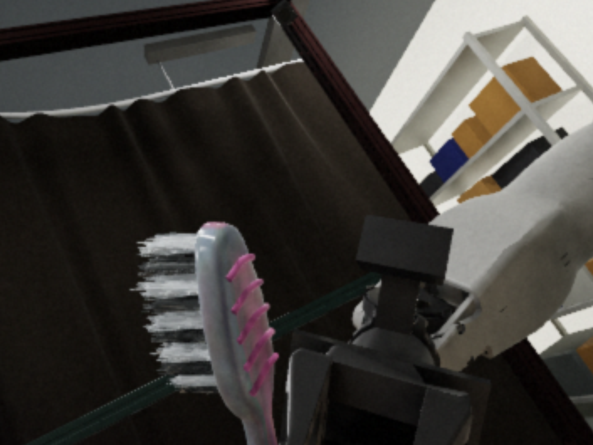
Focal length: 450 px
Of the spot at (488,286) and the spot at (372,224), the camera is closer to the spot at (372,224).
Straight-line distance, the spot at (278,175) to the spot at (207,146): 30.2 centimeters.
In this image, the depth of the spot at (207,146) is roughly 177.2 centimeters.
